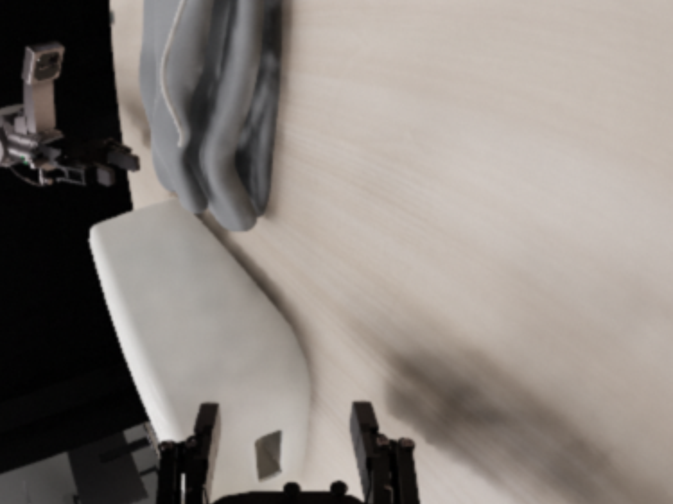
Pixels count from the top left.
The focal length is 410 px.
Measured from the camera, the folded grey sweatpants at (223, 139) are 182 millimeters away.
From the camera's viewpoint, the closer of pixel (594, 63) and pixel (383, 121) is pixel (594, 63).
Comparing how far pixel (183, 167) and pixel (503, 217) are from the camera, the nearer is pixel (503, 217).
As far as I can tell, pixel (196, 325) is 235 millimeters from the camera.
From the viewpoint of this photo, pixel (286, 243) is 223 millimeters away.
A string stretched from the folded grey sweatpants at (223, 139) to pixel (183, 167) would measure 34 millimeters.
From the lens, pixel (356, 95) is about 147 millimeters away.
The actual distance between pixel (356, 95) and pixel (196, 325) is close to 165 millimeters.
